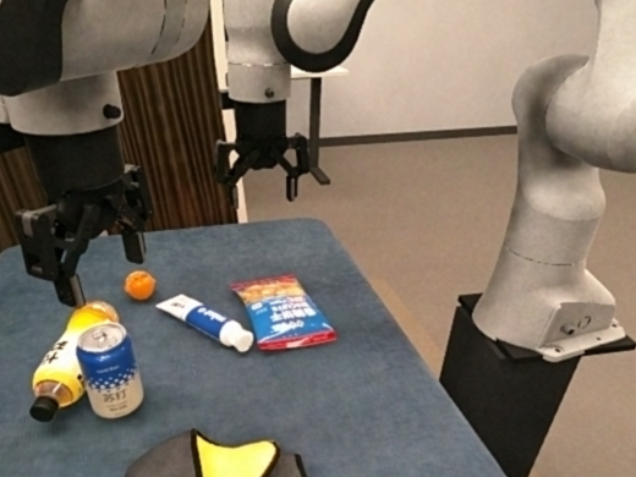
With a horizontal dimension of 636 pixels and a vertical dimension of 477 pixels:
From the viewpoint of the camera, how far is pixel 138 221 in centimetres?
48.1

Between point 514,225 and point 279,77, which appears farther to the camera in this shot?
point 514,225

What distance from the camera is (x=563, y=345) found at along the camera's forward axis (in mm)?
718

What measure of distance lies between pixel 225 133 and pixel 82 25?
136.8 centimetres

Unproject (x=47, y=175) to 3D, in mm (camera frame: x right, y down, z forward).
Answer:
(-225, -50, 378)

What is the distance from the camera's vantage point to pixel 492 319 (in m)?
0.741

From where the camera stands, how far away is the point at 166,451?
471 millimetres

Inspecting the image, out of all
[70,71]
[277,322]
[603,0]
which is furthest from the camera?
[277,322]

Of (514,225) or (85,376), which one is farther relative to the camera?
(514,225)

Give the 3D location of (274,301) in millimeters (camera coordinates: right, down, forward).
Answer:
(-75, 108, 757)

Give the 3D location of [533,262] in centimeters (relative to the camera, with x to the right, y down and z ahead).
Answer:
(29.5, 3.9, 67.9)

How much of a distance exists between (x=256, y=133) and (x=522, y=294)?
447 millimetres

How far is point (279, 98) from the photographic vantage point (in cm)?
66.1

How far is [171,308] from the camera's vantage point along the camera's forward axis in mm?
753

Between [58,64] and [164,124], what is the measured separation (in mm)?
1281

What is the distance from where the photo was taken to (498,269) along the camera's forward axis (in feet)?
2.410

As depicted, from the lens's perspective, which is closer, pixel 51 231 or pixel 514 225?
pixel 51 231

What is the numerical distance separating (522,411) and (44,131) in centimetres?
78.4

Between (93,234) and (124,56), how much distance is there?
0.194m

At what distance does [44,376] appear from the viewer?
543 mm

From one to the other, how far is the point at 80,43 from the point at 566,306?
67.9 centimetres

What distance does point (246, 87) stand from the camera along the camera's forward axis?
2.115ft

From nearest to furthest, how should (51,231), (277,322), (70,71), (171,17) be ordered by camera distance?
(70,71), (171,17), (51,231), (277,322)
